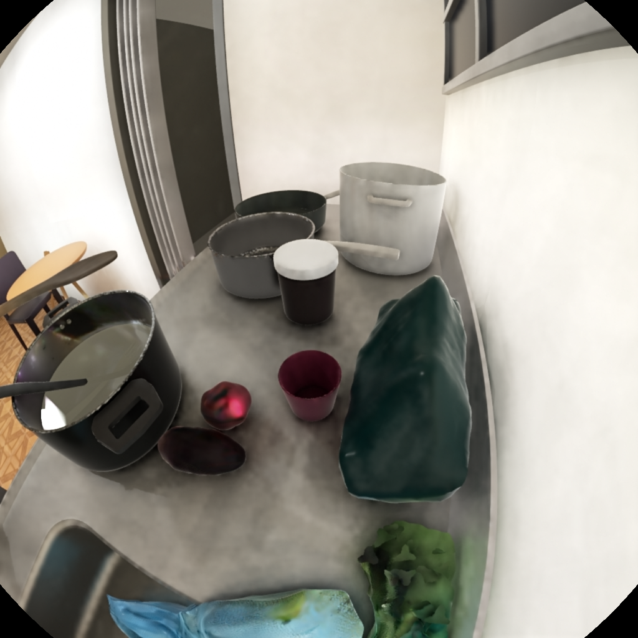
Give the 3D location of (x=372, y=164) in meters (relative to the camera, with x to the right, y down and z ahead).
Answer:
(0.126, -0.362, 0.596)

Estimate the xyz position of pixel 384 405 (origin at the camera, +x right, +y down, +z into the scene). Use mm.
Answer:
(54, 71, 223)

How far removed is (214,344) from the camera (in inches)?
16.94

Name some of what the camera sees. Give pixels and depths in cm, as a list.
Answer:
- dark metal pot (105, 351): 34.4 cm
- dark sweet potato (204, 446): 24.9 cm
- green leafy vegetables (410, 610): 13.2 cm

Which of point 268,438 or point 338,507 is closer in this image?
point 338,507

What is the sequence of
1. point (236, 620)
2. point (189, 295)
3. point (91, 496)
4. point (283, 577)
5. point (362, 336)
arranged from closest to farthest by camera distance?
point (236, 620)
point (283, 577)
point (91, 496)
point (362, 336)
point (189, 295)

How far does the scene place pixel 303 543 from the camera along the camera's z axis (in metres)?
0.219

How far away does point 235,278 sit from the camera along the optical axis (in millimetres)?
483

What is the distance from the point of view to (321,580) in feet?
0.619

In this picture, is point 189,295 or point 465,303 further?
point 189,295

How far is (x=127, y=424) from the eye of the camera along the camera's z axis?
0.793 ft

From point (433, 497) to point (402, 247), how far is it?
43.2 cm

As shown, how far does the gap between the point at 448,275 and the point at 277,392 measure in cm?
37.3

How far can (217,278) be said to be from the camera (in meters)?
0.576

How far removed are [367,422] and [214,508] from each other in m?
0.191

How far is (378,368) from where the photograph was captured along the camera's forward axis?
26.2 cm

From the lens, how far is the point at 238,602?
5.99 inches

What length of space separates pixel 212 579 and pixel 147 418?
17.5 centimetres
